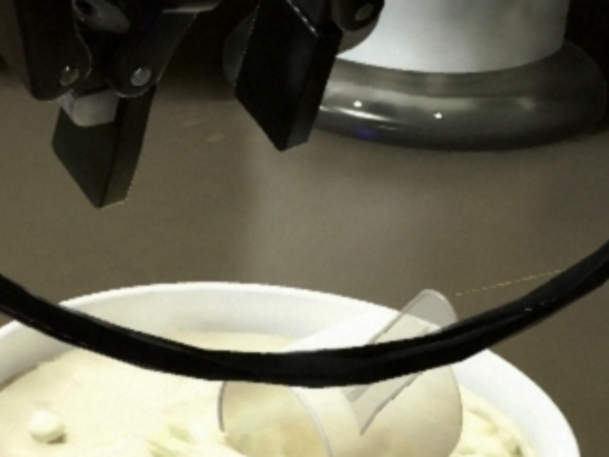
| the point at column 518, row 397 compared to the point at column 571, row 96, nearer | the point at column 518, row 397 |
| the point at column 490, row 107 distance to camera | 98.5 centimeters |
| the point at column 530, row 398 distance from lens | 63.3 centimeters |
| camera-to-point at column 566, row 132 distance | 99.7 centimeters |
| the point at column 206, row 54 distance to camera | 105.5 centimeters |
